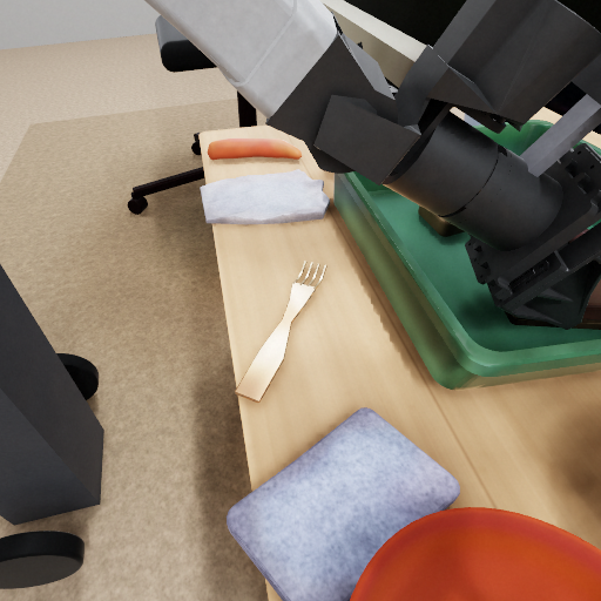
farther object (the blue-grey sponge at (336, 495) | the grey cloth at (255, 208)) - the grey cloth
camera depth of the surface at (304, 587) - 21 centimetres
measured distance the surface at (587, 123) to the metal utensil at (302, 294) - 23 centimetres
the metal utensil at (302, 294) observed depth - 38 centimetres
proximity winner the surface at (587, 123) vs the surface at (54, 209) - the surface at (587, 123)
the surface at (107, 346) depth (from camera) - 89 centimetres
